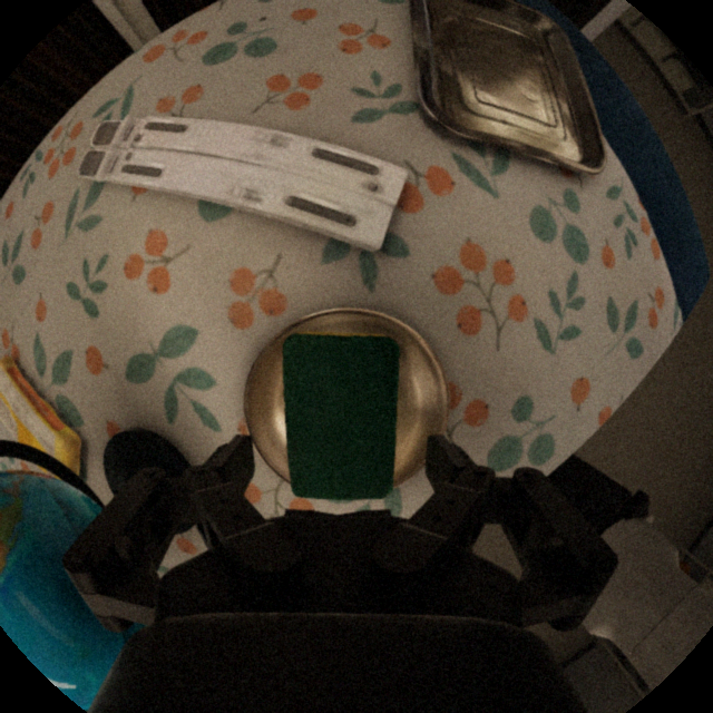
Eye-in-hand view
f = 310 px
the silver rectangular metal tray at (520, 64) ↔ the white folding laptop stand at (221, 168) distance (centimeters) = 30
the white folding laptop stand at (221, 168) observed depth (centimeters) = 17
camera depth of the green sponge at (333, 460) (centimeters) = 18
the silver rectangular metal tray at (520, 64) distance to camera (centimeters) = 17
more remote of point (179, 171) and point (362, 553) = point (179, 171)
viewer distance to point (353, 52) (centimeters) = 17
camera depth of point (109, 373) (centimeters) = 20
